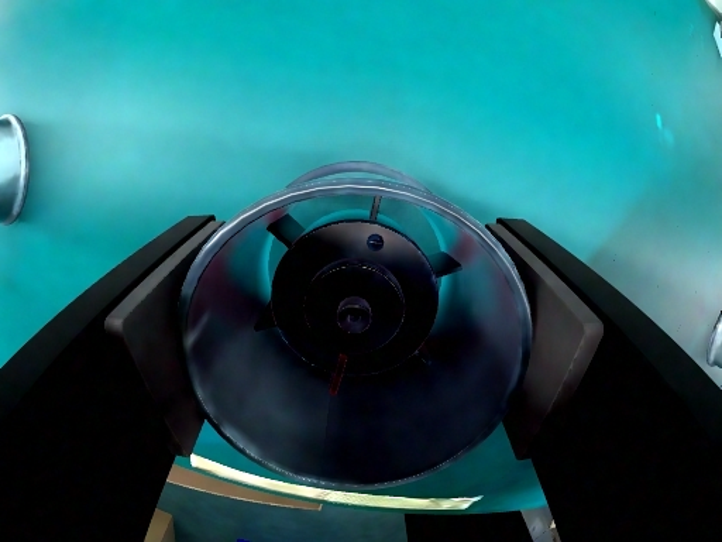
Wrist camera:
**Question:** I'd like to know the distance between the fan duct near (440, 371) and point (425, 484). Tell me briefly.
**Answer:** ~124 mm

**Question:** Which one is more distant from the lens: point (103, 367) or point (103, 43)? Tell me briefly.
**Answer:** Point (103, 43) is farther.

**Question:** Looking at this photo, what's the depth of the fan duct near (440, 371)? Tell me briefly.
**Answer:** I'd estimate 70 mm.

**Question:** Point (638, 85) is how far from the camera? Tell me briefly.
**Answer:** That's 93 mm.

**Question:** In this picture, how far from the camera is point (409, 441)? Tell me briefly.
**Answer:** Maybe 58 mm.

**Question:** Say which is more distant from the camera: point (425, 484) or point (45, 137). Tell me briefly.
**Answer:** Looks like point (425, 484).

